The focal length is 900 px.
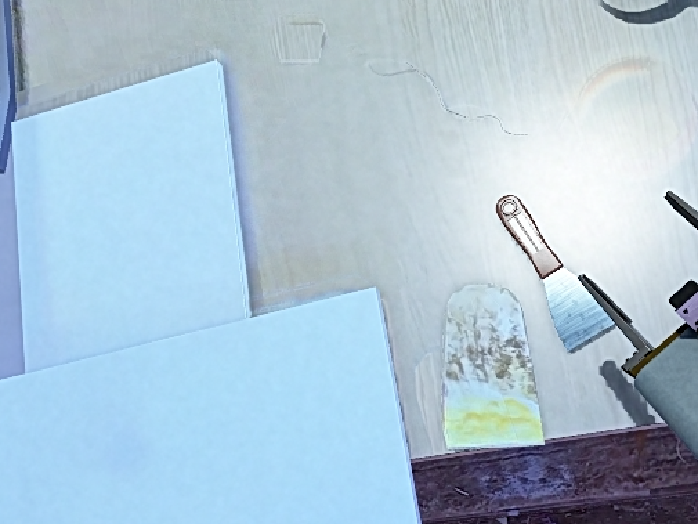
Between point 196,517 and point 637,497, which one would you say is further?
point 637,497

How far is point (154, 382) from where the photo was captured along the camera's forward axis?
101.3cm

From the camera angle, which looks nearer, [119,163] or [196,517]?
[196,517]

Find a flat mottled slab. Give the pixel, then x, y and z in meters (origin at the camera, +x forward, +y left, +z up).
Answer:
(473, 403), at (0.933, -0.128, -0.147)

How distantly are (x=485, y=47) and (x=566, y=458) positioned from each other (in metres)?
1.042

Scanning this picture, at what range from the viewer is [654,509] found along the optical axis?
1.832 metres

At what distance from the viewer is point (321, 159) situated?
1058mm

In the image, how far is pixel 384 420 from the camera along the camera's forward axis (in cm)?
92.4

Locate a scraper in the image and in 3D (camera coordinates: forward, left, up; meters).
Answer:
(585, 320), at (0.918, -0.237, -0.059)

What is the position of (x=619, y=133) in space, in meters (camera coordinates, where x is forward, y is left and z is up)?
(0.963, -0.280, 0.132)

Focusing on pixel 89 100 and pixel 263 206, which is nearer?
pixel 263 206

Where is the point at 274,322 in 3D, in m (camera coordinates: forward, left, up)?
(0.987, 0.083, -0.067)

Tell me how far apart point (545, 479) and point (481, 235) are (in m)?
0.987

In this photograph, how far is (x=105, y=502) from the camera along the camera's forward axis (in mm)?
995

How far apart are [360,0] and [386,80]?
0.363ft

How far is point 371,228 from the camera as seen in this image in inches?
40.08

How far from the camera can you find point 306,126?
3.525 feet

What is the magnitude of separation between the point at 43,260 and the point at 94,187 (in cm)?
11.2

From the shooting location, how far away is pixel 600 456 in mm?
1792
